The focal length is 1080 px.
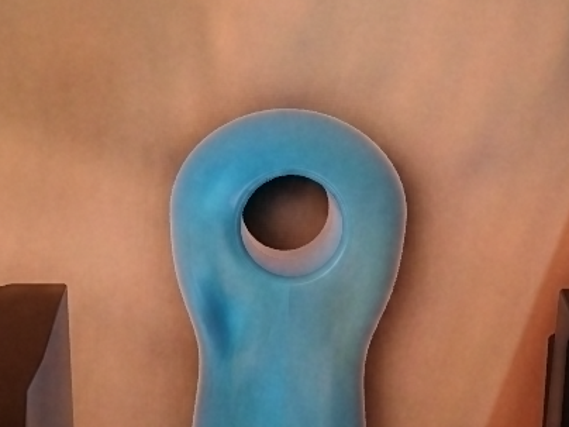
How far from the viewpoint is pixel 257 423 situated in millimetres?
105

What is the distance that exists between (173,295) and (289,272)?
20mm

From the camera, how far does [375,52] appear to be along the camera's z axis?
0.12m

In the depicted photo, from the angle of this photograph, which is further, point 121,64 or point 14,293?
point 121,64

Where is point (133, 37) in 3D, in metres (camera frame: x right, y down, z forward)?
(-0.016, -0.018, 0.113)

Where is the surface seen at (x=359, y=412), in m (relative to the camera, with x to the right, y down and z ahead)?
(0.008, 0.020, 0.109)

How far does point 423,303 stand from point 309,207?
1.7 cm

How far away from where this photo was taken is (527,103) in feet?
0.38

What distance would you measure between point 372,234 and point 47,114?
3.7 cm

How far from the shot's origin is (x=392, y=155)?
11.7cm

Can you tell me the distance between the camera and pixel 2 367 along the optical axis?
0.07 m

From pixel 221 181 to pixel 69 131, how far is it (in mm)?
22

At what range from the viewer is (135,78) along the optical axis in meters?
0.11

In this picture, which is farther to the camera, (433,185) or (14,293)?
(433,185)

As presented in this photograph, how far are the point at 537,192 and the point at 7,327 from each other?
0.203 ft

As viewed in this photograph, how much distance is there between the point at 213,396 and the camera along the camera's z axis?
10.7cm

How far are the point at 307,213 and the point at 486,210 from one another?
2.0 cm

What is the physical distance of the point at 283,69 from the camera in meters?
0.12

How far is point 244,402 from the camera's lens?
10.5cm

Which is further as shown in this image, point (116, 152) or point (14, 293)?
point (116, 152)

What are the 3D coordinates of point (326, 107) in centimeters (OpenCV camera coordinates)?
(0.4, -1.1, 11.6)
